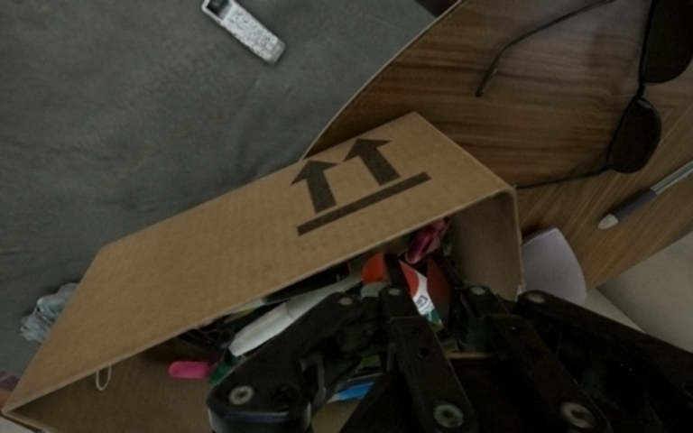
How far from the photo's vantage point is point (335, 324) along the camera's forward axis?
105 millimetres

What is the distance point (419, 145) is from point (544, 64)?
12.6 cm

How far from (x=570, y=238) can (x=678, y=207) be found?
0.447 ft

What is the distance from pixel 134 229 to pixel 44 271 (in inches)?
9.10

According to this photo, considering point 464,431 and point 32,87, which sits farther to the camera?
point 32,87

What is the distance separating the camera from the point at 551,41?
0.720 feet

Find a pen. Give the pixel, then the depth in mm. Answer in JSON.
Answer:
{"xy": [632, 207], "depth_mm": 326}

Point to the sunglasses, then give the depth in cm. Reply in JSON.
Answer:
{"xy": [640, 146], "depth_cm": 26.0}

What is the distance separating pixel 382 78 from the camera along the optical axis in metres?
0.205

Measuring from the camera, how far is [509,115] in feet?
0.798

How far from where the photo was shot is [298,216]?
167 millimetres

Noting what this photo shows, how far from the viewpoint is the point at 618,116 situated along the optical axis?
0.887 ft

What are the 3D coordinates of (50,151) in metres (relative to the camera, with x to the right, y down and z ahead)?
(-0.543, -0.120, 0.605)

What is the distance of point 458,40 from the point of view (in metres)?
0.204

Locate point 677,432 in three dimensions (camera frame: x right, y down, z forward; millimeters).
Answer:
(76, 50, 76)

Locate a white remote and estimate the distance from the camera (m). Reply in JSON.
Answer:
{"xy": [254, 41], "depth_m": 0.581}

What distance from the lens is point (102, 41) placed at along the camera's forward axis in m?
0.540

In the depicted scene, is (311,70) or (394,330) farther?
(311,70)

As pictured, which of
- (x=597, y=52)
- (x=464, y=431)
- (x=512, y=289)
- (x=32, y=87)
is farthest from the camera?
(x=32, y=87)

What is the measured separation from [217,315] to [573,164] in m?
0.307
